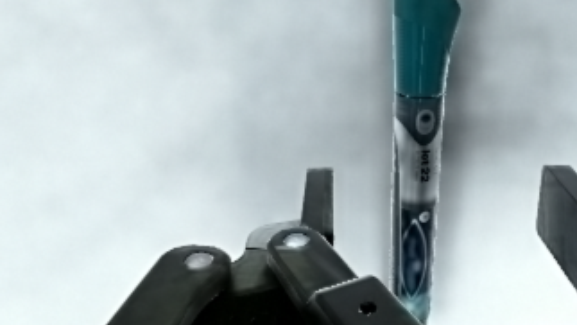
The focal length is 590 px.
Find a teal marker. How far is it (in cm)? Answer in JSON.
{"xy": [418, 243], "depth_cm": 20.3}
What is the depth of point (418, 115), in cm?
18.7
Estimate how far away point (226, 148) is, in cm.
20.7
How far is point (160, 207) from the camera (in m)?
0.213
